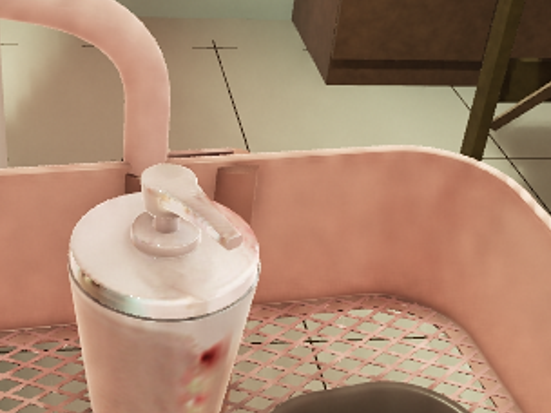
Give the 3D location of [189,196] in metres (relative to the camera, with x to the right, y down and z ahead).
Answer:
(-0.031, -0.004, 0.329)

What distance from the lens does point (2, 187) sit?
387 millimetres

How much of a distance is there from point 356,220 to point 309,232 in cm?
2.5

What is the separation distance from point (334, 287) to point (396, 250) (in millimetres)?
37

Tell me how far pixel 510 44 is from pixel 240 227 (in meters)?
1.317

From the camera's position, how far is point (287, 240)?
45.2cm

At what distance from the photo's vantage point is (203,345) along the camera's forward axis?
0.343m

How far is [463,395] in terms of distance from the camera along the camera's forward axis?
1446 millimetres

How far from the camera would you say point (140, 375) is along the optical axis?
13.70 inches

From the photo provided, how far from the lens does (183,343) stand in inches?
13.28

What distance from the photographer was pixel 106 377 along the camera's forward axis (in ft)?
1.174

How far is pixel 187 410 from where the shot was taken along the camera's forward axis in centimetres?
36.7

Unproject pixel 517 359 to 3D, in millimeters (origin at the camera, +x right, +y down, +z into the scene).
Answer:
(113, 72, 431)
